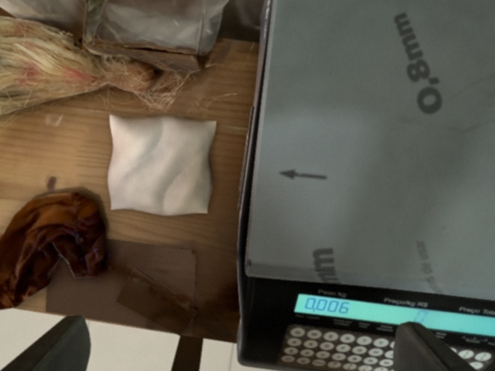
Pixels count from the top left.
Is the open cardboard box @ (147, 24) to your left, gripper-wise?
yes
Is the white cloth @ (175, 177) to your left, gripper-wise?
yes
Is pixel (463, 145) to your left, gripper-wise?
no
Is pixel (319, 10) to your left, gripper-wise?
no
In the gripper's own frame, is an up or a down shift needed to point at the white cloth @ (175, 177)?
down
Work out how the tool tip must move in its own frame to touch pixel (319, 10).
6.5 cm to the right, 6.5 cm up and 24.1 cm forward
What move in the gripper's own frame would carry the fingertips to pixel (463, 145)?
17.6 cm to the right, 2.5 cm down and 19.2 cm forward
